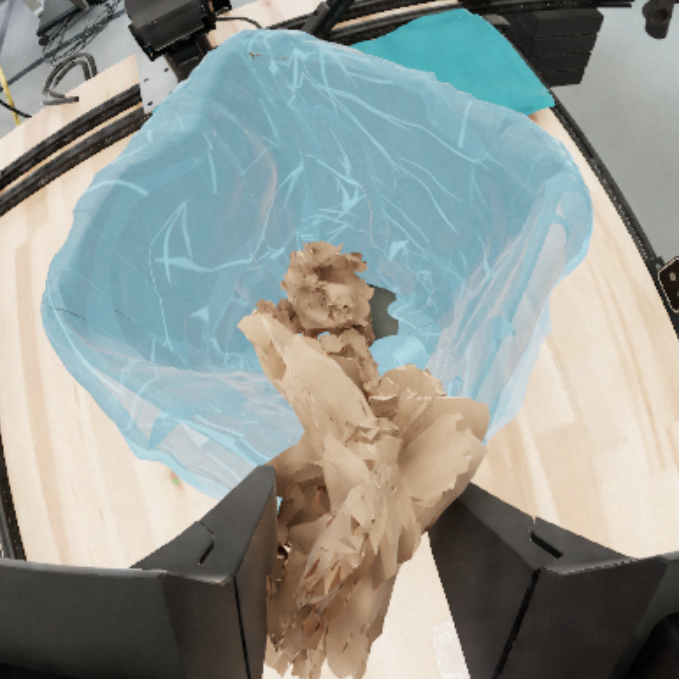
From where the picture was taken, the surface at [348, 279] is about 37.3 centimetres away.
From the lens, the brown crumpled paper ball at [316, 293] is about 35.1 centimetres away.
Along the camera's viewing axis, the surface at [485, 660] is 6.7 centimetres out.
Of the surface at [637, 328] and the surface at [465, 14], the lower depth value goes to the surface at [637, 328].
